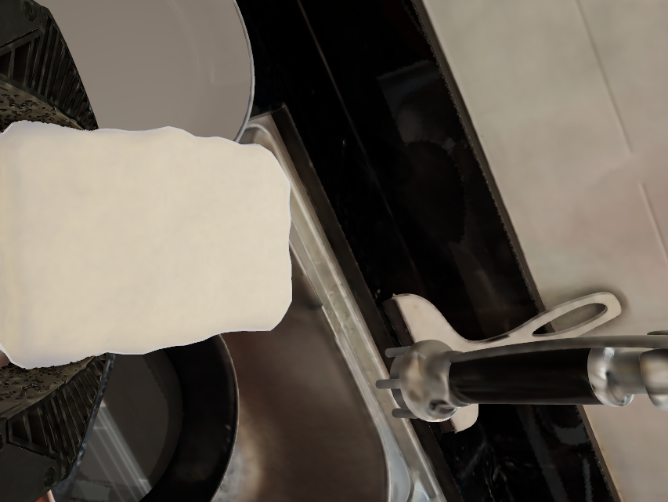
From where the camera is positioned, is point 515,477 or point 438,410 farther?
point 515,477

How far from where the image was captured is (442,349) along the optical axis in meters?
0.346

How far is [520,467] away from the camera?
56.1 centimetres

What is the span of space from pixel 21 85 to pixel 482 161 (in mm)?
388

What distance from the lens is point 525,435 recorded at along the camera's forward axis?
541 mm

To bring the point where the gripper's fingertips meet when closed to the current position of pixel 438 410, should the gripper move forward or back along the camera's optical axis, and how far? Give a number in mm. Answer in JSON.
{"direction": "forward", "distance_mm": 136}

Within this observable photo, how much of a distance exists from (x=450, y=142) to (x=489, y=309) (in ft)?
0.509

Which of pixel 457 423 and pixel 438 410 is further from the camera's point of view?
pixel 457 423

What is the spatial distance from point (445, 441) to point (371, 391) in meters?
0.088

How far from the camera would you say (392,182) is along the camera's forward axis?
0.510 meters

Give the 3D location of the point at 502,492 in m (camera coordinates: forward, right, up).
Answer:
(0.570, 0.170, -0.245)

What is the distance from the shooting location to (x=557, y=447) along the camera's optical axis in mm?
526

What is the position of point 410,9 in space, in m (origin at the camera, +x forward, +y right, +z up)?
(0.438, 0.060, 0.189)

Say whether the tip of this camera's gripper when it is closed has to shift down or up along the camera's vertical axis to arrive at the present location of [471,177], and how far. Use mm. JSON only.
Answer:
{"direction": "up", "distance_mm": 58}

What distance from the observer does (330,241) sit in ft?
1.578

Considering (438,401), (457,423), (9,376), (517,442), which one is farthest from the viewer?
(517,442)

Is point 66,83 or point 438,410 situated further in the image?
point 438,410

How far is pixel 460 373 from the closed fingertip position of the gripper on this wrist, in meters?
0.206

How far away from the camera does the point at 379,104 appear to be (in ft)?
1.595

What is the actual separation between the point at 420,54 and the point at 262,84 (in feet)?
0.423

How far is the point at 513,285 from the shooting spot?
0.484m

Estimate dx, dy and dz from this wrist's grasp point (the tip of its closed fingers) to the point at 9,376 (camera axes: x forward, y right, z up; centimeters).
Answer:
(-4.7, -0.6, -3.8)

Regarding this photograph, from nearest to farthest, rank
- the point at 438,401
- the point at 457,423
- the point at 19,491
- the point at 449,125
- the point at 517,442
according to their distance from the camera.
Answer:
the point at 19,491
the point at 438,401
the point at 449,125
the point at 457,423
the point at 517,442

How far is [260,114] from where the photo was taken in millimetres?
432

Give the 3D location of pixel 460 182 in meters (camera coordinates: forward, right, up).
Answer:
(0.473, 0.106, 0.058)

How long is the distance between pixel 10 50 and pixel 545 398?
0.858ft

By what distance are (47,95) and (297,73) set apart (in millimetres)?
347
